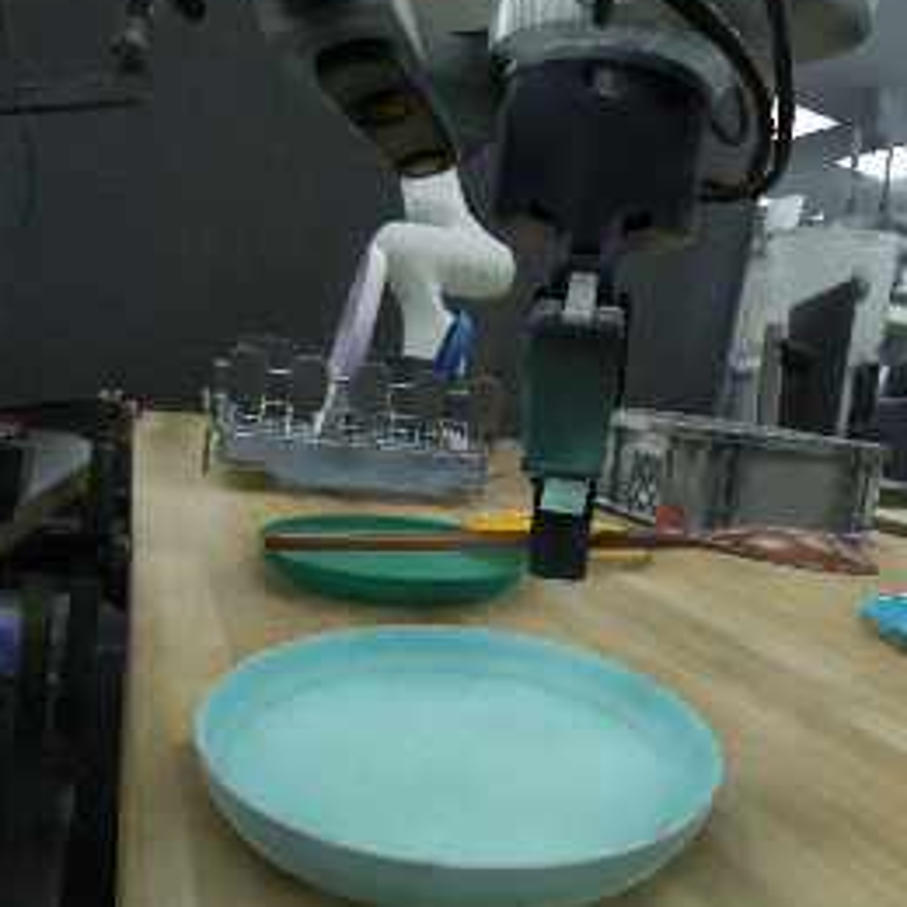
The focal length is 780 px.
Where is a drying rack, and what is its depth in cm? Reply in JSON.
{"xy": [263, 381], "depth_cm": 76.9}
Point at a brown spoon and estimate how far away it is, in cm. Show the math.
Pixel: (751, 538)
Endpoints: (609, 530), (865, 554)
Size in pixels = sqrt((865 - 609)^2 + (554 - 530)^2) = 257 px
True size ≈ 9.2 cm
Depth = focal length * true size / size in pixels = 780 * 9.2 / 257 = 27.9 cm
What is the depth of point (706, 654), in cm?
45.6
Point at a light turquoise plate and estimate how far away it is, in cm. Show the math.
Pixel: (483, 790)
Endpoints: (202, 770), (722, 770)
Size in pixels = 722 - 202 = 520 px
True size ≈ 17.2 cm
Depth = focal length * true size / size in pixels = 780 * 17.2 / 520 = 25.8 cm
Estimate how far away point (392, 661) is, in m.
0.363
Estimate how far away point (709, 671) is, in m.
0.428
